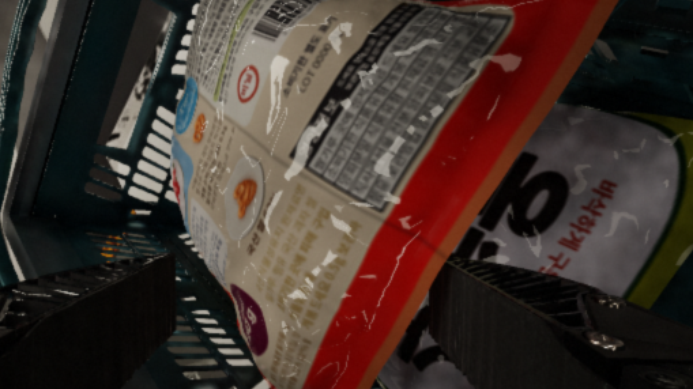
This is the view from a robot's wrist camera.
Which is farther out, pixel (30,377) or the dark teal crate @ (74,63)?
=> The dark teal crate @ (74,63)
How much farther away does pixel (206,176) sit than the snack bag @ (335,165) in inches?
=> 1.7 in
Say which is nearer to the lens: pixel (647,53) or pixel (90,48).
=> Pixel (647,53)
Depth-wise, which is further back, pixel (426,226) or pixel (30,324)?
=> Pixel (426,226)
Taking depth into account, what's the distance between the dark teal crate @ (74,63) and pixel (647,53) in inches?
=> 9.6 in
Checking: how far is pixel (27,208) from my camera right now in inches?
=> 7.5 in
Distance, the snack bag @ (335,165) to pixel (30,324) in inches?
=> 3.1 in
